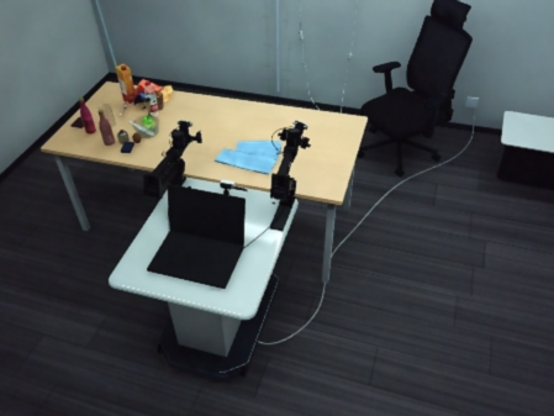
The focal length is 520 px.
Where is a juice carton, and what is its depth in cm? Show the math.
Pixel: (124, 85)
Edge pixels: (121, 64), (131, 102)
Span in the image = √((131 - 121)² + (102 - 64)²) = 39 px
Real span ≈ 24.3 cm
Depth = focal length × real span / span in the image = 520 × 24.3 / 39 = 324.0 cm
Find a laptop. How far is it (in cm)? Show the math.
Pixel: (215, 230)
Edge pixels: (190, 281), (210, 191)
Span in the image = √((210 - 190)² + (281 - 191)²) = 92 px
Real span ≈ 41.0 cm
Depth = focal length × real span / span in the image = 520 × 41.0 / 92 = 231.7 cm
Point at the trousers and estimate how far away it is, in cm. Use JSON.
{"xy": [251, 154], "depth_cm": 293.8}
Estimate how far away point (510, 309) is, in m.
3.011
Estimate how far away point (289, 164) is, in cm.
237.2
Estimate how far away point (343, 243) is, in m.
3.424
